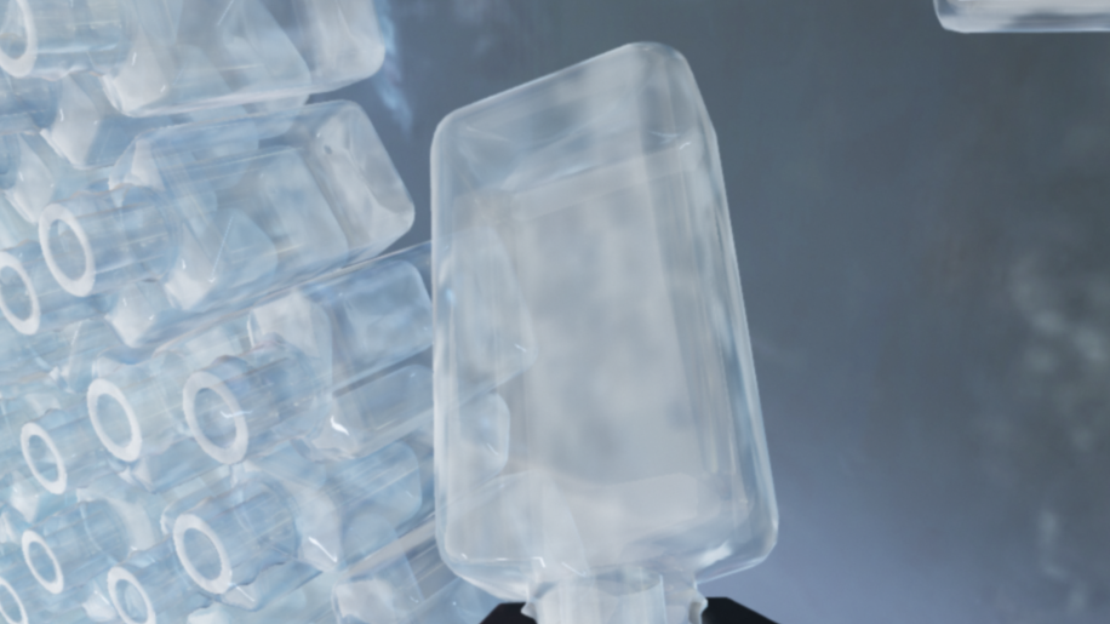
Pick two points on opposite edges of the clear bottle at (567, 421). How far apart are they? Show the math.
True span ~ 3.5 cm
Edge pixels: (434, 443), (758, 390)
Span in pixels = sqrt((758 - 434)**2 + (443 - 390)**2) = 328 px
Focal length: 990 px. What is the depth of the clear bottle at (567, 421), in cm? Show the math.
Distance = focal length * true span / span in pixels = 990 * 3.5 / 328 = 10.6 cm
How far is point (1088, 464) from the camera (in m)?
0.166
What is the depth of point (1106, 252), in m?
0.154
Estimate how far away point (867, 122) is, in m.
0.168
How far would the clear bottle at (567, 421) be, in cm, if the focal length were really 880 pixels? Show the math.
Distance = focal length * true span / span in pixels = 880 * 3.5 / 328 = 9.4 cm
